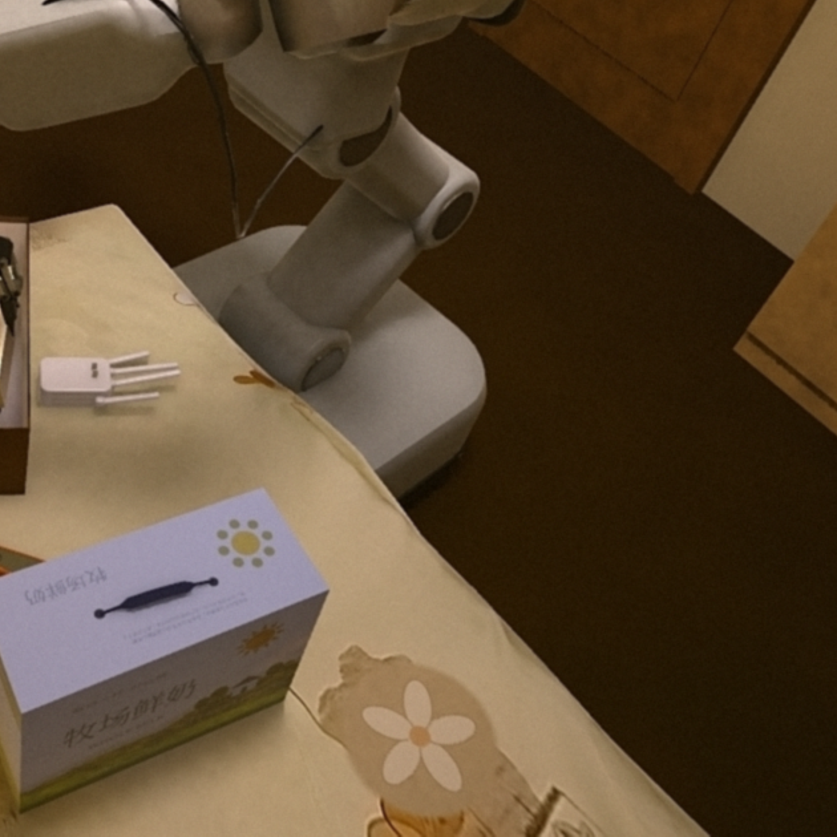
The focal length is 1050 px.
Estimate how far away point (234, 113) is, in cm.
283.8
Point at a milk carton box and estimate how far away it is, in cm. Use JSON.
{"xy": [184, 622], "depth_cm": 86.0}
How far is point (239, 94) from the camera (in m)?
1.388
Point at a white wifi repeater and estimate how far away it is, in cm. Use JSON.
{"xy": [64, 379], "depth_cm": 124.8}
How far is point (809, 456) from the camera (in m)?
2.341
